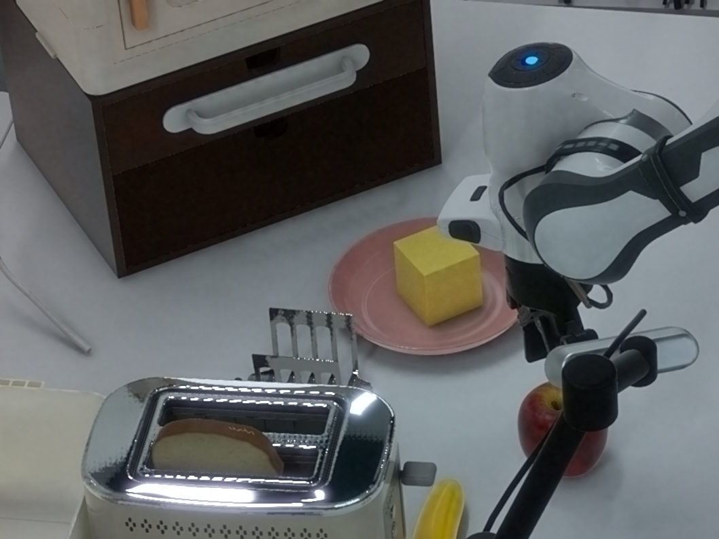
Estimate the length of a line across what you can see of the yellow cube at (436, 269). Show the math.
Actual size ≈ 8.5 cm
Endpoints: (422, 231), (455, 316)
Size in the image = sqrt((455 - 422)^2 + (316 - 231)^2) = 91 px
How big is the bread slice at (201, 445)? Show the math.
Actual size ≈ 9.9 cm
Endpoints: (153, 443), (275, 449)
Size in the image = sqrt((275 - 153)^2 + (449 - 443)^2) = 122 px
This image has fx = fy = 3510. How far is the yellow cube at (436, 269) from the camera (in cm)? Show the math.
Distance from the camera = focal length * actual size / size in the image = 3510 * 8.5 / 91 = 327.9 cm
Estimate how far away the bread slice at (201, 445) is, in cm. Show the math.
Distance from the camera = focal length * actual size / size in the image = 3510 * 9.9 / 122 = 284.8 cm
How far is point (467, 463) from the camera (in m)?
3.124
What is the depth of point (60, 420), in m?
3.047
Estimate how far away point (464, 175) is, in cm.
344.2
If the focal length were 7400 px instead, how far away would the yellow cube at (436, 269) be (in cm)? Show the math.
Distance from the camera = focal length * actual size / size in the image = 7400 * 8.5 / 91 = 691.2 cm
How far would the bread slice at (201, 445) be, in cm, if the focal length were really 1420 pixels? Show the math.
Distance from the camera = focal length * actual size / size in the image = 1420 * 9.9 / 122 = 115.2 cm
